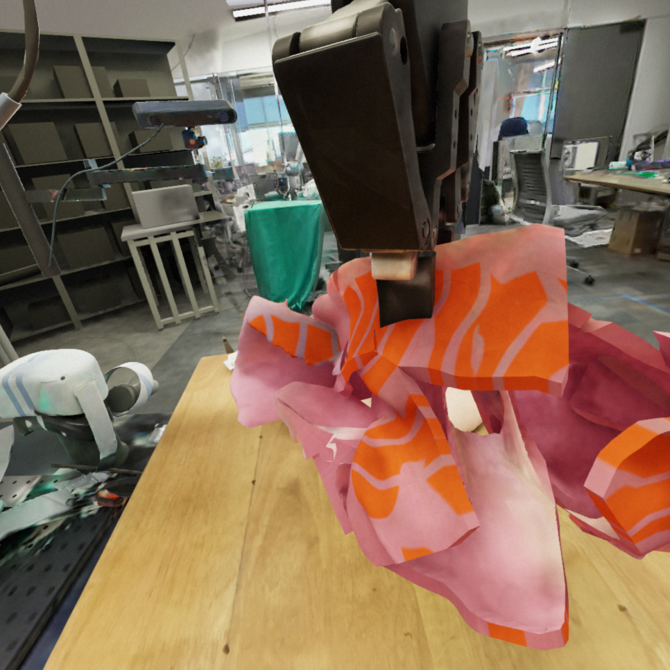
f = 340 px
[request] Pick the farther one: the spot at pixel <468, 503> or the spot at pixel <190, 417>.
[reply] The spot at pixel <190, 417>
[request] Estimate depth: the white rounded equipment at <78, 374>. Give it in centimetres.
[reply] About 51.7 cm
[request] Judging from the image, how far is the spot at pixel <366, 127> from the white rounded equipment at <78, 374>? Give it in centimetres.
[reply] About 59.9 cm
[request] Does the spot at pixel <497, 570> sit beyond the 30 cm mark from the camera?
[reply] No
[request] Looking at this photo, what's the depth of the spot at pixel <127, 632>? Give it in centimetres.
[reply] About 31.1 cm
[request] How far away from the viewer does the spot at pixel <238, 447> sit? Give it in centimetres.
[reply] About 46.6 cm
[request] Tell me: the spot at pixel <496, 661> or the spot at pixel <366, 127>, which is nearer the camera?
[reply] The spot at pixel <366, 127>
